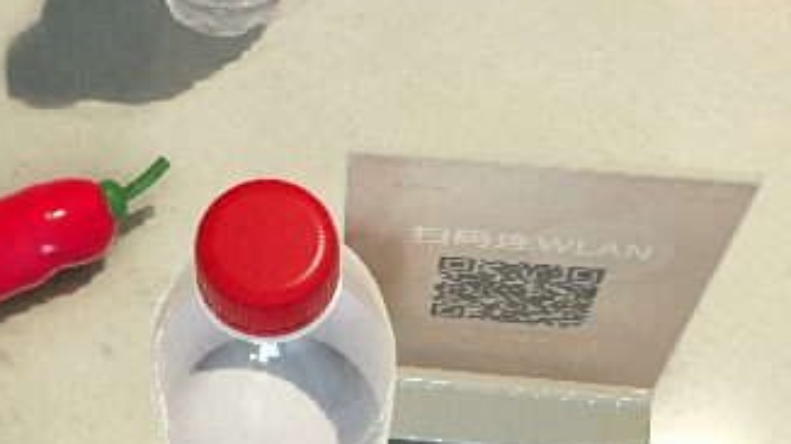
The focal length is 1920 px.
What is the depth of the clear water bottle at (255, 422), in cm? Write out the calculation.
Actual size ≈ 5.8 cm
Edges: (158, 426), (390, 418)
Size in the image = √((390 − 158)² + (426 − 418)²) = 232 px
Distance = focal length × actual size ÷ size in the image = 1920 × 5.8 ÷ 232 = 48.0 cm
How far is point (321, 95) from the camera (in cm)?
64.8
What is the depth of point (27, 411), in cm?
61.5
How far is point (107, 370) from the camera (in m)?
0.62
